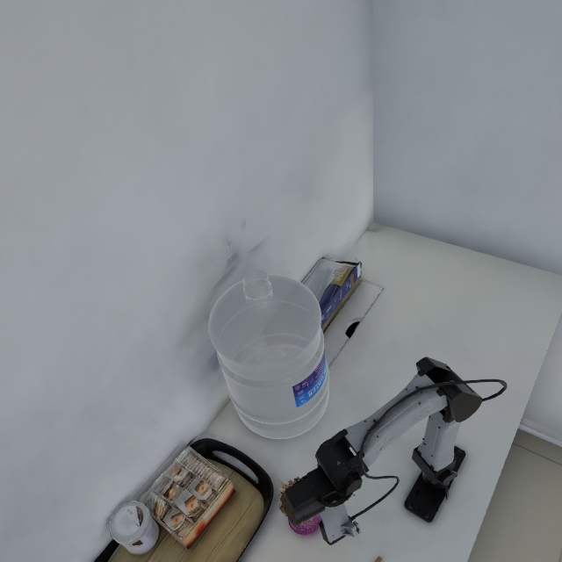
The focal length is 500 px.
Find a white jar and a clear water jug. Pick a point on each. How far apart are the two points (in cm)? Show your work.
White jar: pixel (144, 547), depth ≈ 113.9 cm
Clear water jug: pixel (257, 320), depth ≈ 108.5 cm
Gap across the image ≈ 58.1 cm
Depth gap = 113.9 − 108.5 = 5.4 cm
Distance = √(gap across the image² + depth gap²) = √(58.1² + 5.4²) = 58.4 cm
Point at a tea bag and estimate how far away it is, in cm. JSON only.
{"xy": [174, 522], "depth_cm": 113.4}
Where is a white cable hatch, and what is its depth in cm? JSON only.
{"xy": [366, 291], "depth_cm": 166.8}
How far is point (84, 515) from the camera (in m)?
1.063
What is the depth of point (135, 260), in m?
0.954
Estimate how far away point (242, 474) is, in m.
1.256
